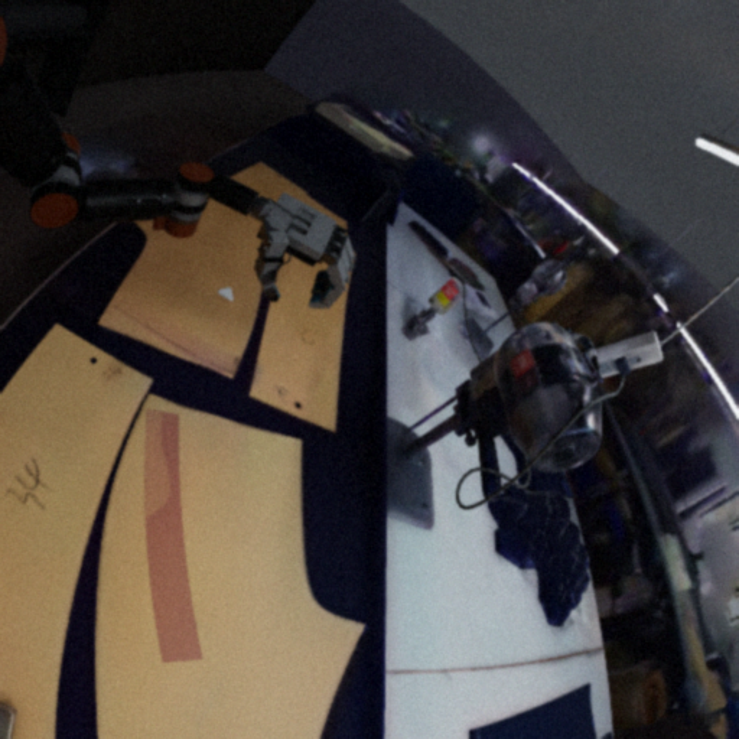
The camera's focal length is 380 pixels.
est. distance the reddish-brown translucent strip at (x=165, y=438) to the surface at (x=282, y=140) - 164cm
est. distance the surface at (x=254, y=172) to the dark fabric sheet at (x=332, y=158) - 59cm
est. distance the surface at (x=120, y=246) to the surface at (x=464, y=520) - 100cm
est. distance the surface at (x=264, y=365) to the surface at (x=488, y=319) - 150cm
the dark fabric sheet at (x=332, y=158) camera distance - 164cm
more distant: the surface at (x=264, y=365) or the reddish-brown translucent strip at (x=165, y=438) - the surface at (x=264, y=365)
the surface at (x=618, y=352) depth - 56cm
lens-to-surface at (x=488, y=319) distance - 194cm
